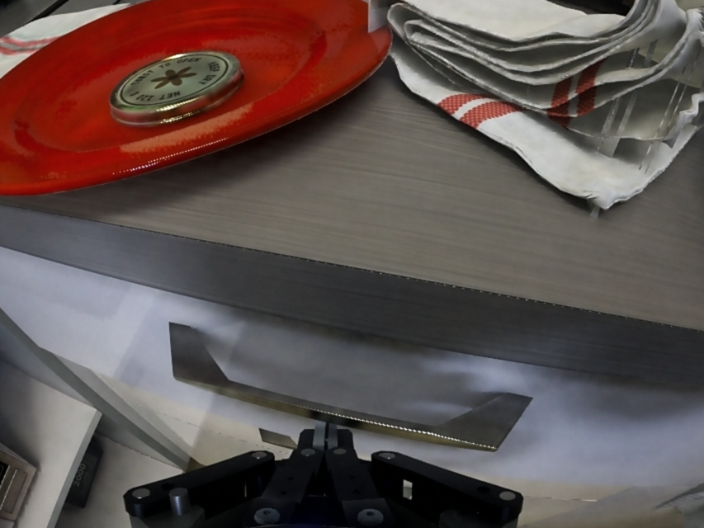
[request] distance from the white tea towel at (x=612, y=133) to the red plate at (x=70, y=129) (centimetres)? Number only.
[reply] 26.4
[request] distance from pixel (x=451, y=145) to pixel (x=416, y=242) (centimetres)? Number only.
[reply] 5.8
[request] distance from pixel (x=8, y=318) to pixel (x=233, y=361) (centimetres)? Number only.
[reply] 31.0
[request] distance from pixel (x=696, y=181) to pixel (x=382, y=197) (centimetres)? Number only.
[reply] 16.8
